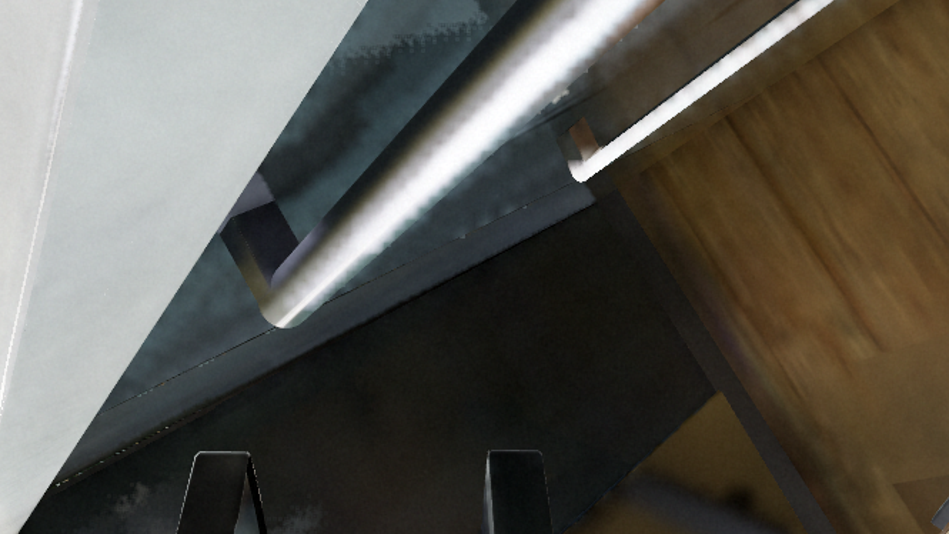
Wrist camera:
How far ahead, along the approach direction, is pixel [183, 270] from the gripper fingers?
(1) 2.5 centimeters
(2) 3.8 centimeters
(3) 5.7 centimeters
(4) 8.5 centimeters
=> 3
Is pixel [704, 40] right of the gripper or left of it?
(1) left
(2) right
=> 2
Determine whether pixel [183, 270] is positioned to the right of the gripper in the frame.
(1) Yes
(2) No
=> 2
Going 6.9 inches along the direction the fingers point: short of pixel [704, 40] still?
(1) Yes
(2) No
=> 1
